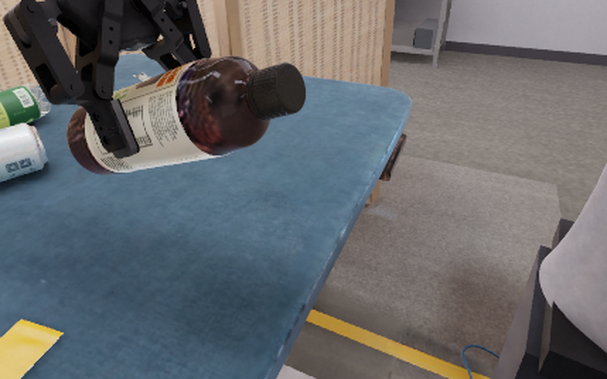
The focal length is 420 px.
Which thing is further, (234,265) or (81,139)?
(234,265)

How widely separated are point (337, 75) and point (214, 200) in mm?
950

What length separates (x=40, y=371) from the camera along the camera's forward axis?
1.059 ft

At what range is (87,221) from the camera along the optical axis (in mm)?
467

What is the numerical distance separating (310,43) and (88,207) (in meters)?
0.912

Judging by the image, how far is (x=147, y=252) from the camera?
42.9cm

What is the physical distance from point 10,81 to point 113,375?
3.486ft

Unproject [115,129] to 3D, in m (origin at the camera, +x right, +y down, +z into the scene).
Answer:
(-0.122, -0.039, 0.261)

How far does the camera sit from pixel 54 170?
553 millimetres

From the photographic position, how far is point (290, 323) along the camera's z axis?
0.365 meters

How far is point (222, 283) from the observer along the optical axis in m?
0.398

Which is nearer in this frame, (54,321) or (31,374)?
(31,374)

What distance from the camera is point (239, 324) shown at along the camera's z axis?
1.189 ft

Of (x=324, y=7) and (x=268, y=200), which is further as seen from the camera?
(x=324, y=7)

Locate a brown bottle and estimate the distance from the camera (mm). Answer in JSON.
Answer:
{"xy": [217, 119], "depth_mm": 232}

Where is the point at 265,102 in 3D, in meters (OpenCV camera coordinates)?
(-0.022, -0.048, 0.226)

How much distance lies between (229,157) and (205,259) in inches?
7.83

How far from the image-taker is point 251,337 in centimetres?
35.3
